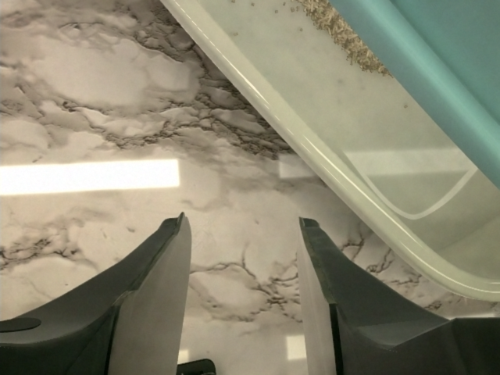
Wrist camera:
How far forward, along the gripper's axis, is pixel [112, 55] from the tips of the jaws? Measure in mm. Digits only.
207
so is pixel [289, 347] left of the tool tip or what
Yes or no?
No.
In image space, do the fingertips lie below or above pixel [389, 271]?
Above.
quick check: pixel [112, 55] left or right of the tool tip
left
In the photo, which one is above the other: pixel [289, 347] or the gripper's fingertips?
The gripper's fingertips.
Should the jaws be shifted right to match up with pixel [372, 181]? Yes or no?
Yes.
